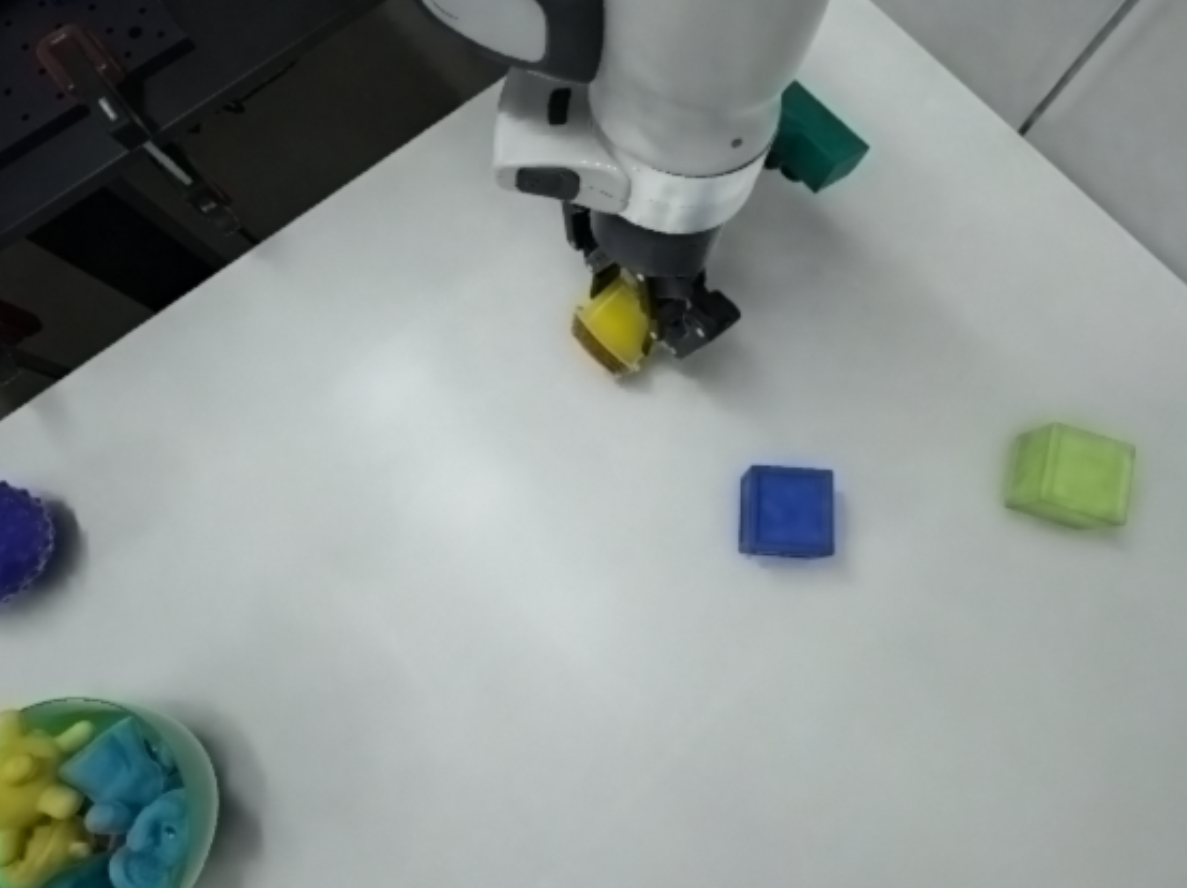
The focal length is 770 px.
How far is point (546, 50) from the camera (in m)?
0.294
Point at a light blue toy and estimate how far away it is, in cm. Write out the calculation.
Location: (95, 771)
Edge pixels: (100, 735), (173, 881)
Size in the image = √((173 − 100)² + (881 − 735)²) = 163 px
Actual size ≈ 9.1 cm
Distance from the camera = focal length × actual size / size in the image = 770 × 9.1 / 163 = 43.0 cm
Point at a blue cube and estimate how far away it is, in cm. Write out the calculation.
Location: (801, 511)
Edge pixels: (740, 510), (832, 514)
Size in the image = √((832 − 740)² + (514 − 510)²) = 92 px
Actual size ≈ 6.2 cm
Distance from the camera = focal length × actual size / size in the image = 770 × 6.2 / 92 = 51.9 cm
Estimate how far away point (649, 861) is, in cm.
48.6
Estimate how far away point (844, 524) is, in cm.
54.5
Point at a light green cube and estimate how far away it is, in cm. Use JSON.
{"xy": [1089, 468], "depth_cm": 50.1}
